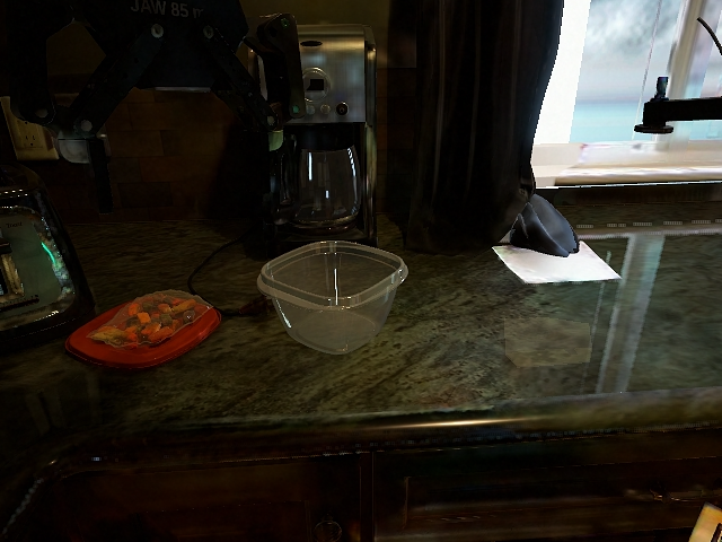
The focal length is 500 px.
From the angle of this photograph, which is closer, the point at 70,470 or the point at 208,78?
the point at 208,78

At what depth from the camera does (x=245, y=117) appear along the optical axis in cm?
31.3

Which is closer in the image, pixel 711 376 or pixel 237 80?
pixel 237 80

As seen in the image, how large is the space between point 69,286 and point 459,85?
68.9 centimetres

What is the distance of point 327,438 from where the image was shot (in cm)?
48.0

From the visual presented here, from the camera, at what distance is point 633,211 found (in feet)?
3.498

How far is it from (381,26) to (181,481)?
81.6 cm

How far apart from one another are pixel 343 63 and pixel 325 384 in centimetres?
46.8

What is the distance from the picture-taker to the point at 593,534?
61.1cm

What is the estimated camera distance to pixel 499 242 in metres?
0.916

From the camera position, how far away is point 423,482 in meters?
0.558

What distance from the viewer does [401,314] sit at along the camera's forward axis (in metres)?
0.678

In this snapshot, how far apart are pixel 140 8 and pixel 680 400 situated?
57.1 centimetres

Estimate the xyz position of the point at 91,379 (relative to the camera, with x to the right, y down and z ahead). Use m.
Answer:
(-0.296, 0.120, 0.555)

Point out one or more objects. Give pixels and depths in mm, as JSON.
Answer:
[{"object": "clear plastic bowl", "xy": [350, 309], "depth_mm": 545}, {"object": "clear food bag", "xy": [165, 307], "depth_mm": 648}, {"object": "coffee carafe", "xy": [334, 184], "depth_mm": 825}, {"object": "power cord", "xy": [258, 302], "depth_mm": 672}, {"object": "red plastic lid", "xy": [81, 348], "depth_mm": 591}, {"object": "white paper", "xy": [530, 262], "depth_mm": 825}]

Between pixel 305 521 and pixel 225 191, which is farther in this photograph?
pixel 225 191

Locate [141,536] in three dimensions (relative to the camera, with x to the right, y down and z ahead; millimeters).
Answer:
(-239, 290, 550)

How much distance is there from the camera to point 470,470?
1.790 feet
